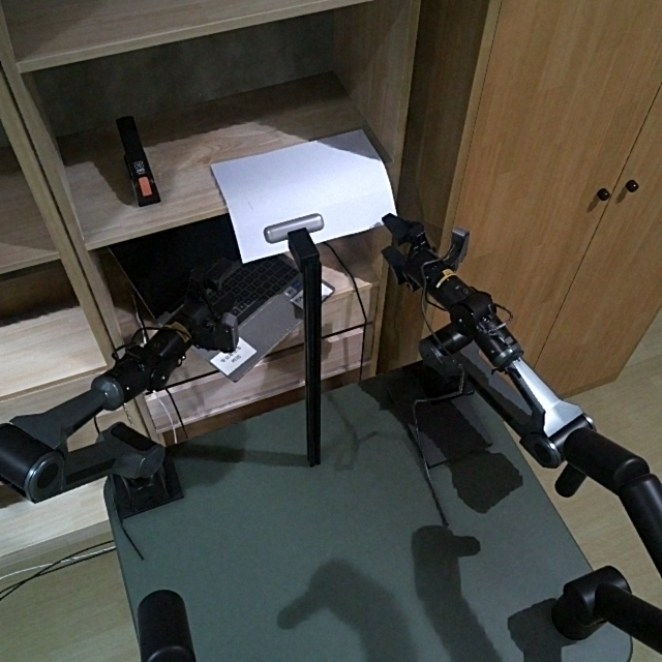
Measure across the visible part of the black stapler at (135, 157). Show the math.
True span: about 15.8 cm
Edges: (122, 117), (150, 204)
Span in pixels = sqrt((150 - 122)^2 + (204 - 117)^2) = 91 px
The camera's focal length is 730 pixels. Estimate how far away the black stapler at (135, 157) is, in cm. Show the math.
Depth = focal length * true span / span in pixels = 730 * 15.8 / 91 = 126.7 cm
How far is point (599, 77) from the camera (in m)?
1.22
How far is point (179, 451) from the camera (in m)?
1.38
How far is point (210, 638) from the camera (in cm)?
118.3
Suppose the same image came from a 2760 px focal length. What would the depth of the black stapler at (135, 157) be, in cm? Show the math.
Depth = focal length * true span / span in pixels = 2760 * 15.8 / 91 = 479.2 cm
